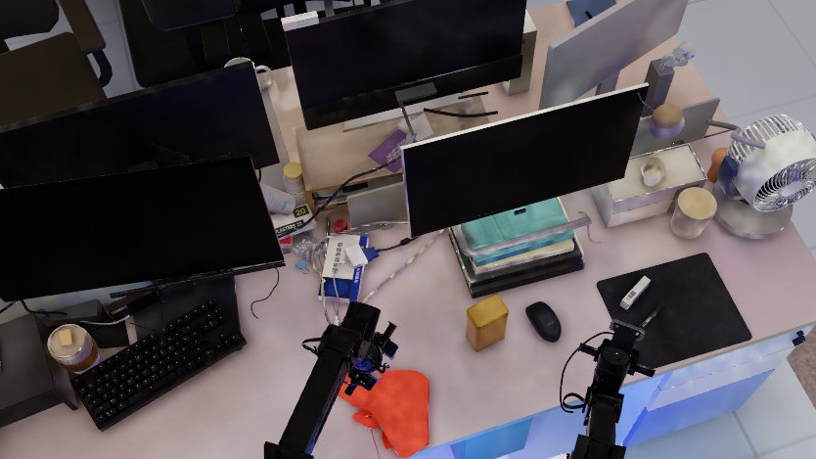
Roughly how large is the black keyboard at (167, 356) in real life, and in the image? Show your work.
Physical span ~ 35.8 cm
Edge pixels: (85, 406), (231, 318)
Span in pixels = sqrt((231 - 85)**2 + (406 - 318)**2) = 170 px
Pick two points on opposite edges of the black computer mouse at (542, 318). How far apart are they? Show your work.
Physical span ~ 10.8 cm
Edge pixels: (533, 303), (557, 340)
Span in pixels = sqrt((557 - 533)**2 + (340 - 303)**2) = 44 px
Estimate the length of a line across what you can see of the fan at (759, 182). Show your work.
Physical span ~ 30.1 cm
Edge pixels: (725, 227), (803, 126)
Span in pixels = sqrt((803 - 725)**2 + (227 - 126)**2) = 128 px
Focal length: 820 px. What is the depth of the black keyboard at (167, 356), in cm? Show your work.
Depth = focal length * physical span / span in pixels = 820 * 35.8 / 170 = 172.7 cm
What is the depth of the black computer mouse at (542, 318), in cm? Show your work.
Depth = focal length * physical span / span in pixels = 820 * 10.8 / 44 = 201.3 cm
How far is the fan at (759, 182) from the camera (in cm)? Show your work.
Depth = focal length * physical span / span in pixels = 820 * 30.1 / 128 = 192.8 cm
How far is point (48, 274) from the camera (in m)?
1.588
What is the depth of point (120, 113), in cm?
160.3
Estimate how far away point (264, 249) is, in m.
1.657
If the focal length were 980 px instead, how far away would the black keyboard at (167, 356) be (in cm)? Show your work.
Depth = focal length * physical span / span in pixels = 980 * 35.8 / 170 = 206.4 cm
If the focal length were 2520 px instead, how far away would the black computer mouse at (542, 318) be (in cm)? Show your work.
Depth = focal length * physical span / span in pixels = 2520 * 10.8 / 44 = 618.5 cm
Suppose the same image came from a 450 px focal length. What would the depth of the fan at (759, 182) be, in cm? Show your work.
Depth = focal length * physical span / span in pixels = 450 * 30.1 / 128 = 105.8 cm
